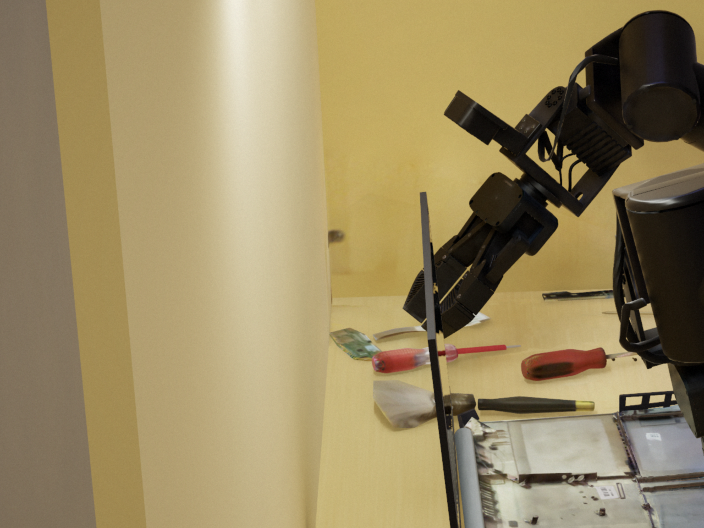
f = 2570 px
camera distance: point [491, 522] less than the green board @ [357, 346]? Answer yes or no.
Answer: yes
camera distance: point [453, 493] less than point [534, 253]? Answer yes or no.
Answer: yes
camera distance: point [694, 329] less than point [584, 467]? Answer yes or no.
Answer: yes
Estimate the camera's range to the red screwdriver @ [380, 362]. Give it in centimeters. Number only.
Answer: 256
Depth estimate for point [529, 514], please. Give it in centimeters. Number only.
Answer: 225
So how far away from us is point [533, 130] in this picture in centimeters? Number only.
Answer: 253
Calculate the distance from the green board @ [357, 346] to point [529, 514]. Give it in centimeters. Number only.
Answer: 44
